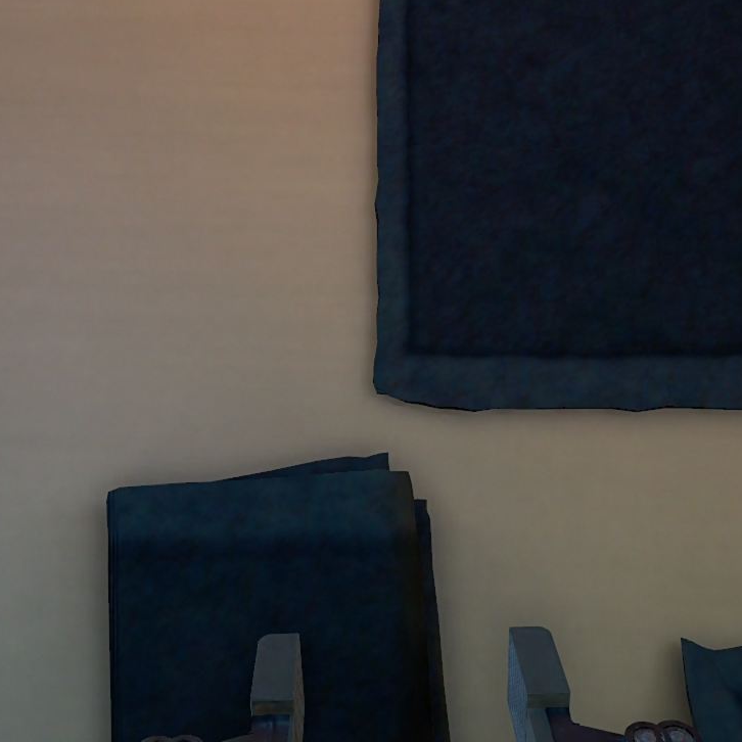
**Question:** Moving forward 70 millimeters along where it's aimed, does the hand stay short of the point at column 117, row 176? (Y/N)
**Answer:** Y

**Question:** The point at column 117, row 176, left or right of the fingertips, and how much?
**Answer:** My estimate is 79 millimeters left.

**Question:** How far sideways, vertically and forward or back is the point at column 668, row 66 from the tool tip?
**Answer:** It's 85 millimeters right, 106 millimeters up and 139 millimeters forward.

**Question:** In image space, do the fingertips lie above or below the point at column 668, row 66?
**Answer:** In the picture, the fingertips are below the point at column 668, row 66.

